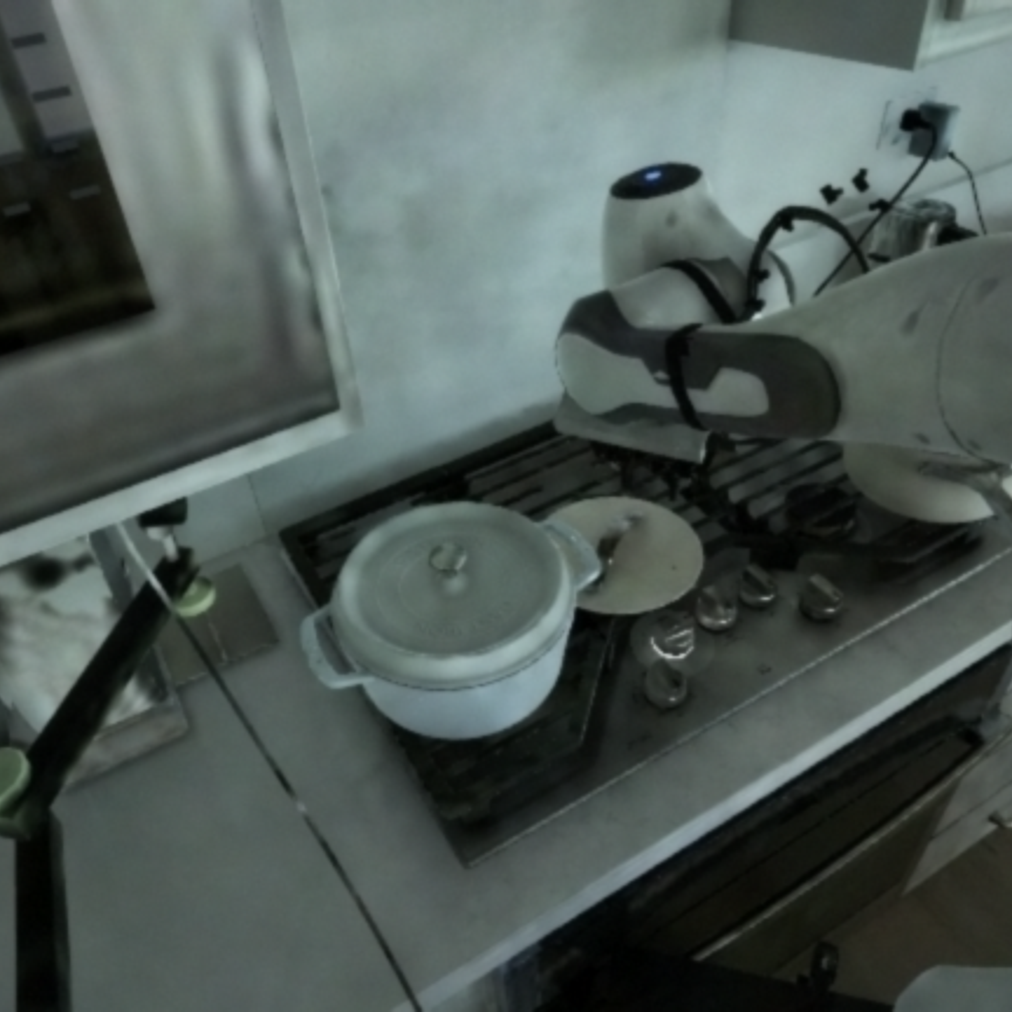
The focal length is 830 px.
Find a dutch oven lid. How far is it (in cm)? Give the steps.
Location: (399, 600)
Edges: (333, 595), (576, 595)
Apparent size = 576 - 333 = 243 px
Actual size ~ 23.3 cm
Distance from the camera = focal length * actual size / apparent size = 830 * 23.3 / 243 = 79.6 cm
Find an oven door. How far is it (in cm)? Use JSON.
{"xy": [764, 921], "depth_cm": 93.3}
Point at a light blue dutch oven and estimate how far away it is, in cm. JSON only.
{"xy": [493, 713], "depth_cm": 77.8}
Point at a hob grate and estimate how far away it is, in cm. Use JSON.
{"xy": [818, 546], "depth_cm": 97.5}
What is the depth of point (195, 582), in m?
0.719
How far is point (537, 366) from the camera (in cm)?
123.7
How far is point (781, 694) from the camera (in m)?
0.877
